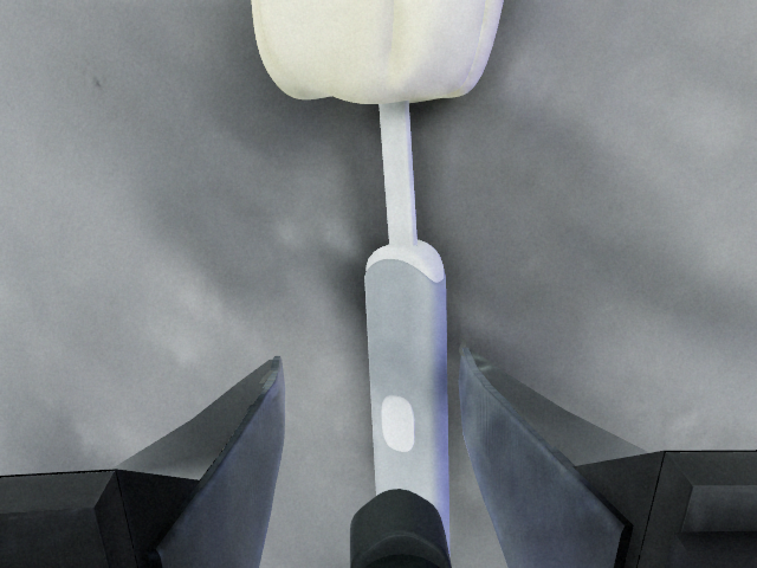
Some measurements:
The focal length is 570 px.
Does the spot at pixel [530, 314] lie left or right of the jaws? Tell me briefly.
Should be right.

Let me know the depth of the spot at pixel [416, 206]. Tell me briefly.
14.6 cm, roughly.

Tell me whether the jaws would still fall short of the spot at pixel [336, 485] once pushed 0.8 cm along their axis.
Yes

